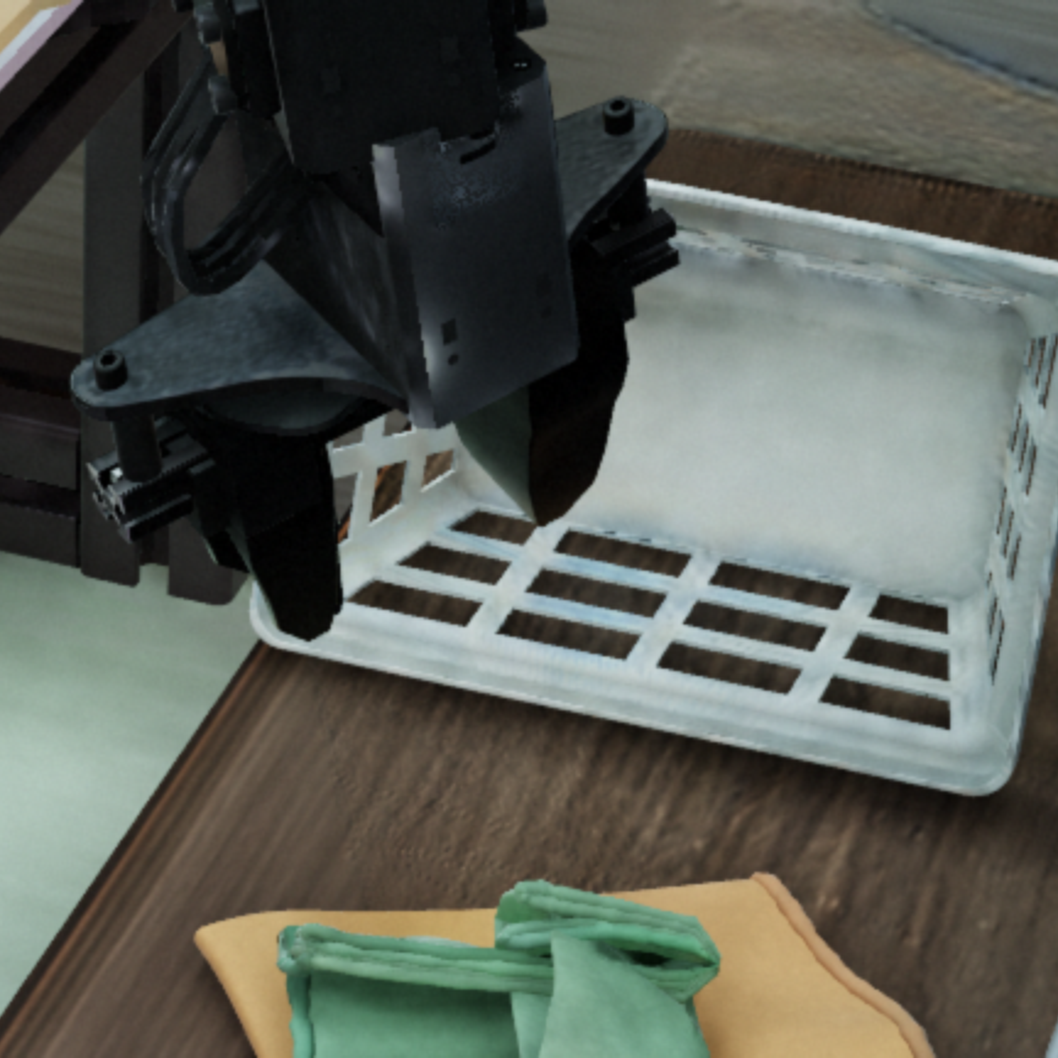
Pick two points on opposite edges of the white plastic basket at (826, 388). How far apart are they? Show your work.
True size ≈ 10.1 cm
Opposite edges: (625, 722), (736, 195)
Size in pixels = sqrt((736 - 625)^2 + (722 - 195)^2) = 539 px
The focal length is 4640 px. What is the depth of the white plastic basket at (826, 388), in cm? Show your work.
Depth = focal length * true size / size in pixels = 4640 * 10.1 / 539 = 86.9 cm
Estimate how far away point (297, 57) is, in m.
0.613
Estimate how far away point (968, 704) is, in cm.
86.3
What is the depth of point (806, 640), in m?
0.893
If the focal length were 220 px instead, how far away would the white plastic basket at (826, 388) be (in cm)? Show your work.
Depth = focal length * true size / size in pixels = 220 * 10.1 / 539 = 4.1 cm
